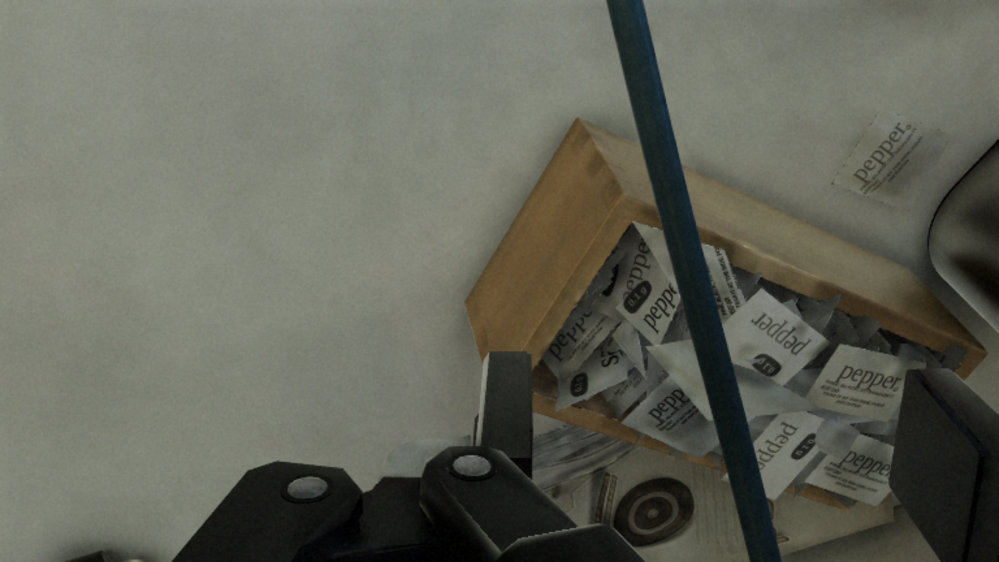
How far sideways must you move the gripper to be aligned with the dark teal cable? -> 21 mm right
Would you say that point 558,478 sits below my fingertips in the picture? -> yes
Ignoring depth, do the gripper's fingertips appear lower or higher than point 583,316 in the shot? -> lower
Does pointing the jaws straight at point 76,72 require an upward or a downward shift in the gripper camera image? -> up
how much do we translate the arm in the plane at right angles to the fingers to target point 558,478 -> 9 mm left / 161 mm down
